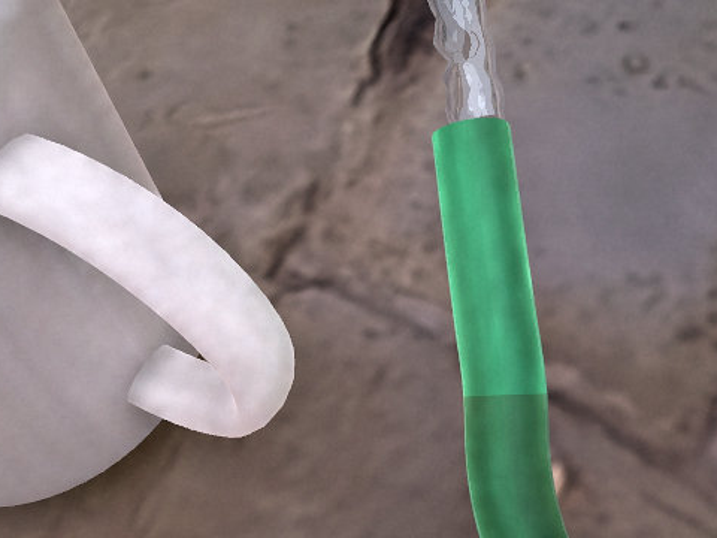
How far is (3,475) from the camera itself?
0.173 m

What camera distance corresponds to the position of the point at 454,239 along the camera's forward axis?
144 millimetres

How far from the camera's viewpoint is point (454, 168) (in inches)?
5.72

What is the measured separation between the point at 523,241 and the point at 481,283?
0.011 meters

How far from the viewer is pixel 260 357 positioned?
0.443 feet

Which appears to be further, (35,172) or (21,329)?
(21,329)

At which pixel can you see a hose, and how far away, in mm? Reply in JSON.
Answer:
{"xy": [486, 147], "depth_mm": 144}

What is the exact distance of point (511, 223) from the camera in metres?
0.143

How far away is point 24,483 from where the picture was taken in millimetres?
177

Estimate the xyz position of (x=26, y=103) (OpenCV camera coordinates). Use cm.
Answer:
(-5.0, -2.5, 13.3)

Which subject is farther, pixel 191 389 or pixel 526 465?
pixel 191 389

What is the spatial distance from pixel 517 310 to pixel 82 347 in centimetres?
7.9

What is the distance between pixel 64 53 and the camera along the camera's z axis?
0.144 meters

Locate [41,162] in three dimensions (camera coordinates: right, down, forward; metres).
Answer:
(-0.046, -0.015, 0.127)

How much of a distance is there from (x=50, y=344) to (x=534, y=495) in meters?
0.086

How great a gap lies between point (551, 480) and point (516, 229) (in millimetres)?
40

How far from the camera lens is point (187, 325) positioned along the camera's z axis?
126 mm

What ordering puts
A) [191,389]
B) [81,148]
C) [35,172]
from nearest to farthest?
[35,172] < [81,148] < [191,389]
